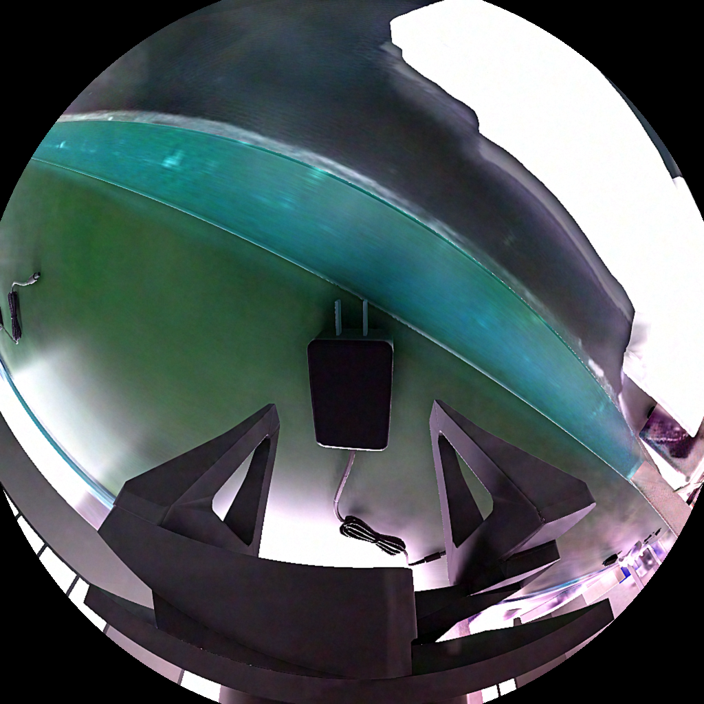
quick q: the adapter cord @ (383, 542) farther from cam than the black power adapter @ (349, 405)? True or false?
true
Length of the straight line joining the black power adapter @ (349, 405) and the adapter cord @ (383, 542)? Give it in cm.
15.1 cm
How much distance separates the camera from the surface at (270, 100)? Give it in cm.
8.6 cm
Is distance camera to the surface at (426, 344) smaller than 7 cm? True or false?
false
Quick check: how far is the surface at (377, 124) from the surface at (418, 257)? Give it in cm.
7.3 cm
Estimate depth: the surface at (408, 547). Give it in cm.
20.9 cm
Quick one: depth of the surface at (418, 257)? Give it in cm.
11.2 cm
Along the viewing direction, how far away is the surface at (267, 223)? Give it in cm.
10.8 cm
